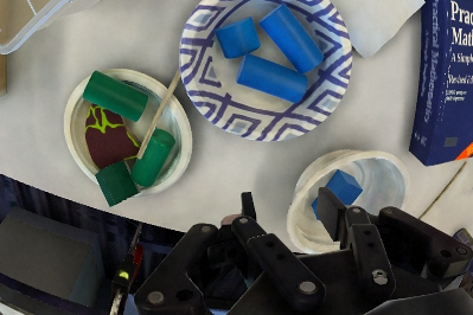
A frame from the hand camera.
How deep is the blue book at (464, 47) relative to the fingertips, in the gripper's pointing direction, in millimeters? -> 38
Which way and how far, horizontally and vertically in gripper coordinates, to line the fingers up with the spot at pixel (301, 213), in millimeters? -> right 54, then down 76
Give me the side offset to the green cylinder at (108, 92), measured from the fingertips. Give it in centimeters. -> left 14.6
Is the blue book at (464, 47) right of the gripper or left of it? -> right
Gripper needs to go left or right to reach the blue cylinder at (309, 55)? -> right
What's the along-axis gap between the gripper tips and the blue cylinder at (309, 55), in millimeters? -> 58
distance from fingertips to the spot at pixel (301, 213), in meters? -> 0.155
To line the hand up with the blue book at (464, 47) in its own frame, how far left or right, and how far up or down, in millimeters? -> right 212, then up 143
